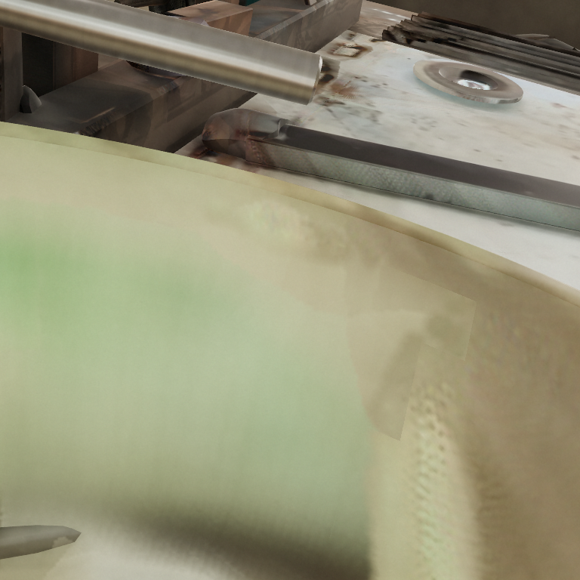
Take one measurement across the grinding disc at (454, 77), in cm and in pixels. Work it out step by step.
Actual size: about 9.9 cm
Edges: (413, 65), (522, 97)
Size in pixels = sqrt((522 - 413)^2 + (97 - 65)^2) = 114 px
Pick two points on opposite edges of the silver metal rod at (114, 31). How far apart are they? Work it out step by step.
Actual size: about 1.5 cm
Edges: (109, 55), (121, 4)
Size in pixels = sqrt((121 - 109)^2 + (55 - 4)^2) = 52 px
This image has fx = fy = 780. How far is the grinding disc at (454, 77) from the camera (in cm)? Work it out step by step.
Depth = focal length * actual size / size in pixels = 780 * 9.9 / 114 = 67.7 cm
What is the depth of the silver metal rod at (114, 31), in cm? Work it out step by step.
Depth = focal length * actual size / size in pixels = 780 * 1.5 / 52 = 22.5 cm
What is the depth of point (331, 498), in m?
0.223
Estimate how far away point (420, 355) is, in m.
0.209
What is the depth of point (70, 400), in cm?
22.2
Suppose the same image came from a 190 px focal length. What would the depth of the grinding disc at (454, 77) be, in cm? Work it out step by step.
Depth = focal length * actual size / size in pixels = 190 * 9.9 / 114 = 16.5 cm
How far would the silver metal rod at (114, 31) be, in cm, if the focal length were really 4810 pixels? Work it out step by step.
Depth = focal length * actual size / size in pixels = 4810 * 1.5 / 52 = 138.8 cm
